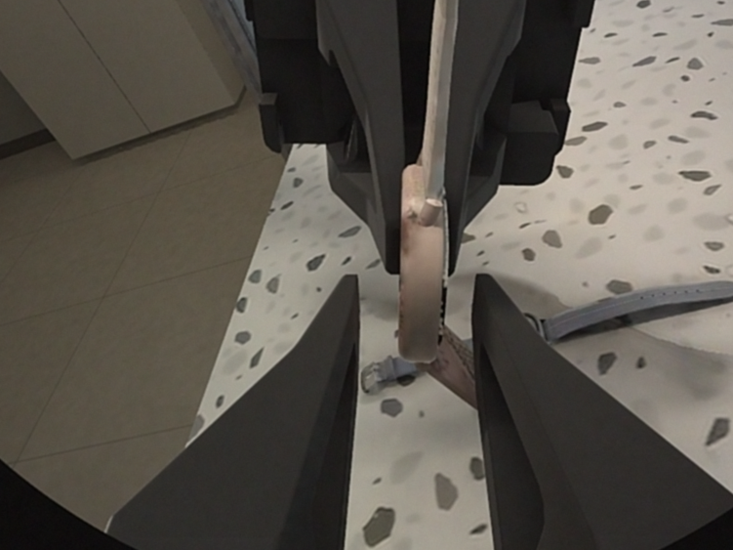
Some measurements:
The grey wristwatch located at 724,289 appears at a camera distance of 33.2 cm.
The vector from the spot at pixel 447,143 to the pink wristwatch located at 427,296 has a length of 4.1 cm.
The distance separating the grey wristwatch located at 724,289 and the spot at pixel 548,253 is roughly 11.1 cm.
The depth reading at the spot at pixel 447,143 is 12.8 cm.
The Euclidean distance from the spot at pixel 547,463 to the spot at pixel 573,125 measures 47.6 cm.
